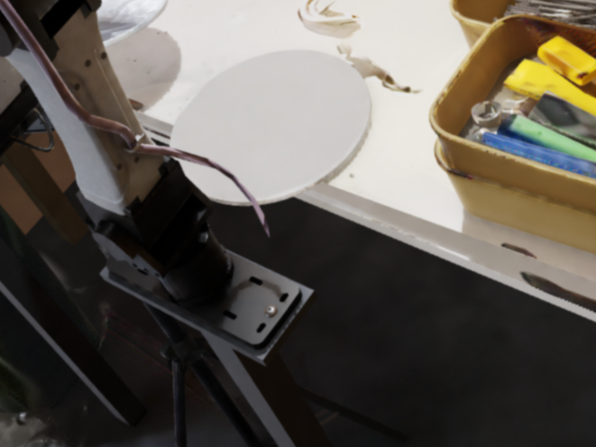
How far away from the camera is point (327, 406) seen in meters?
1.605

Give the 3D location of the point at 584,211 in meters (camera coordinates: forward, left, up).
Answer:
(0.789, -0.221, 0.009)

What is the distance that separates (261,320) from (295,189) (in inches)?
5.48

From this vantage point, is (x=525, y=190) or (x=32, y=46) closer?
(x=32, y=46)

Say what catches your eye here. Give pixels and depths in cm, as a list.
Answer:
- light grey disc [316, 127]: 101.6 cm

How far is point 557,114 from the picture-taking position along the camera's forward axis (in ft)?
2.686

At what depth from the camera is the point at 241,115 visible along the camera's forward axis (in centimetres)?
105.8

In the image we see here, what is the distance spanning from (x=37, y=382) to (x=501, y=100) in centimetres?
126.0

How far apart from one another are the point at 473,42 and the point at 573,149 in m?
0.222

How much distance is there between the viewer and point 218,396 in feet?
5.165

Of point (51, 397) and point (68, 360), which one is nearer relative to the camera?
point (68, 360)

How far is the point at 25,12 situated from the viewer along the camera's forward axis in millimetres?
647

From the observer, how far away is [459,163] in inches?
33.04

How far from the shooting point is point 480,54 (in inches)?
34.42

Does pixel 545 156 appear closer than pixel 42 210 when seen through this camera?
Yes

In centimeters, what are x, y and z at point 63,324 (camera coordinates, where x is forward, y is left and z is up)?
(162.9, 37.2, -16.1)

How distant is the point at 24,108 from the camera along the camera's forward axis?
89.3cm

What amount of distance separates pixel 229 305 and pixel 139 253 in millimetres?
106
